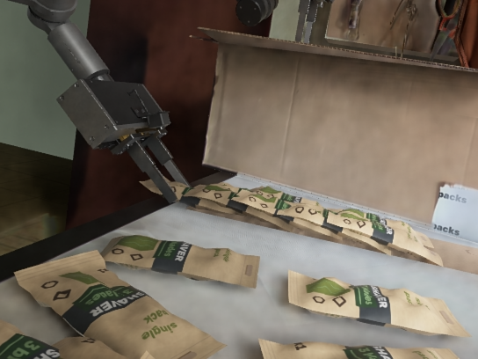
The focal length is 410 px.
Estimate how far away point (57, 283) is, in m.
0.296
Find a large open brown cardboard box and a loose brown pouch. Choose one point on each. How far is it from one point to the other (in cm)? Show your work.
Large open brown cardboard box: pixel (336, 134), depth ≈ 72.2 cm
Loose brown pouch: pixel (159, 258), depth ≈ 36.6 cm
Gap across the image ≈ 24.0 cm
Depth gap = 72.2 - 36.6 = 35.6 cm
Distance = sqrt(gap across the image^2 + depth gap^2) = sqrt(24.0^2 + 35.6^2) = 42.9 cm
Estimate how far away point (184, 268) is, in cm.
36.3
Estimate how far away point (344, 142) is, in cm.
71.7
